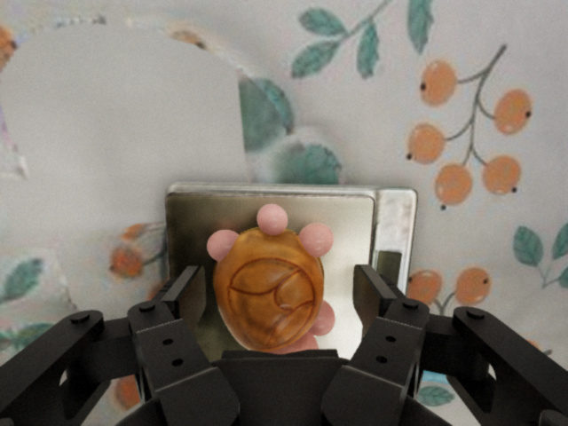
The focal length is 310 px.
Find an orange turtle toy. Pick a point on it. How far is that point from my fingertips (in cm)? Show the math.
Where the fingertips would meet: pixel (279, 282), depth: about 14.9 cm
Orange turtle toy: pixel (251, 303), depth: about 12.3 cm
Forward = object depth - fingertip depth = 12.3 - 14.9 = -2.6 cm
Right of the fingertips: about -1.1 cm
Down from the fingertips: about 0.2 cm
Distance = sqrt(forward^2 + right^2 + down^2) = sqrt((-2.6)^2 + (-1.1)^2 + 0.2^2) = 2.8 cm
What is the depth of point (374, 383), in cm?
5.9
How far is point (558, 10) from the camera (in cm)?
14.6
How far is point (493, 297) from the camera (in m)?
0.178
